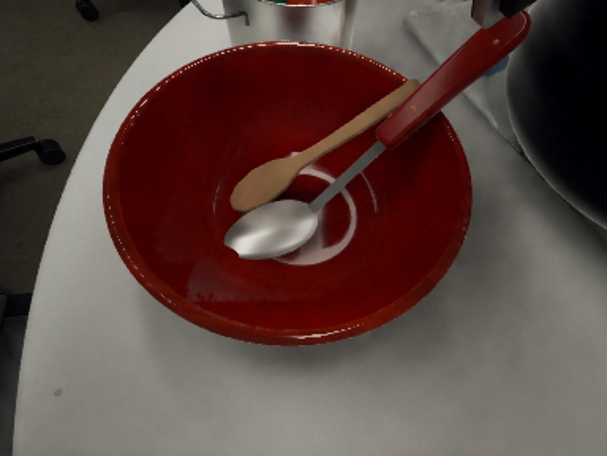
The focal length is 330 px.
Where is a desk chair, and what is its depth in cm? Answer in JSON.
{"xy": [5, 149], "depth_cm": 84.9}
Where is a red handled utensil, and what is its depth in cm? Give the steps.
Location: (443, 84)
Edge pixels: (238, 257), (530, 26)
Size in pixels = √((530 - 238)² + (257 - 26)²) = 372 px
Physical size ≈ 18.4 cm
Distance from the camera = focal length · physical size / size in pixels = 330 · 18.4 / 372 = 16.3 cm
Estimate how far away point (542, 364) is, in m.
0.181
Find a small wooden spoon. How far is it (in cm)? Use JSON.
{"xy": [278, 178], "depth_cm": 19.0}
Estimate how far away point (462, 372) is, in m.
0.174
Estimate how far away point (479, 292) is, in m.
0.195
